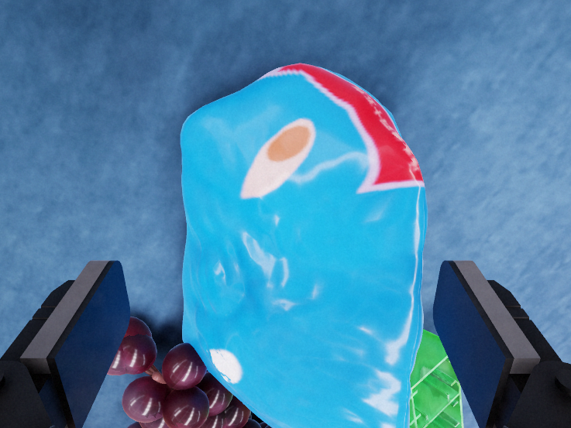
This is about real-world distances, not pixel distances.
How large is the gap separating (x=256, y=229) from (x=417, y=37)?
0.10 m

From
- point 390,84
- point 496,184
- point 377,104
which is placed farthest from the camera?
point 496,184

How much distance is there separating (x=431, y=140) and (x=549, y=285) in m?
0.10

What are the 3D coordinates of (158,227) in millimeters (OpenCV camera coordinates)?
(-58, 6, 204)

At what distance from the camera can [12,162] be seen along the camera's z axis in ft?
0.62

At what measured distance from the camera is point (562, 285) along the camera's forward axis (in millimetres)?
225

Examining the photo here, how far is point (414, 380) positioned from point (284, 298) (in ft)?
0.30

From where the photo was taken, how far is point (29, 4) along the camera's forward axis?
0.16 metres

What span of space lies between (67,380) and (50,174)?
126 millimetres

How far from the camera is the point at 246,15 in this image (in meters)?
0.16

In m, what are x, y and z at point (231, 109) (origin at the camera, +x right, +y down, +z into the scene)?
(-0.017, -0.033, 0.142)

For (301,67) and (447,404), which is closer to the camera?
(301,67)

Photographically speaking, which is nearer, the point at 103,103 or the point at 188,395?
the point at 103,103

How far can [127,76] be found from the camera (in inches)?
6.81

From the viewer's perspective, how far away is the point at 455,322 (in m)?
0.11

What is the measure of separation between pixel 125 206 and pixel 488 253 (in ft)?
0.56

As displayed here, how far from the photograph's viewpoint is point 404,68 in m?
0.17

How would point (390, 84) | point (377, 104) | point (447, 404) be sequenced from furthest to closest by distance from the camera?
point (447, 404) > point (390, 84) > point (377, 104)

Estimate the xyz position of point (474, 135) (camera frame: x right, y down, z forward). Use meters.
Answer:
(0.079, -0.033, 0.188)

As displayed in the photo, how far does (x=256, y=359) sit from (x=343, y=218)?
0.06 meters

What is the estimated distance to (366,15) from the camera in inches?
6.50

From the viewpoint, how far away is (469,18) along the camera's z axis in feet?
0.55
